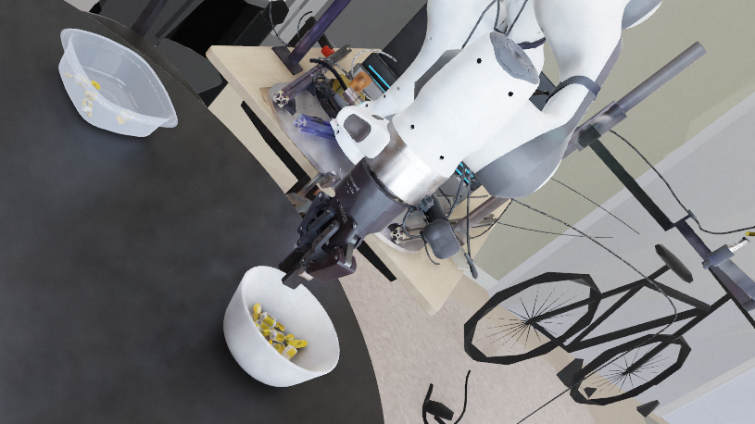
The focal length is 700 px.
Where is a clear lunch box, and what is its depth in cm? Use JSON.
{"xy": [123, 85], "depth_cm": 108.8}
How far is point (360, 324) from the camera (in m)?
2.79
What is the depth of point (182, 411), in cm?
76.1
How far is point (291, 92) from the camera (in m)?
1.42
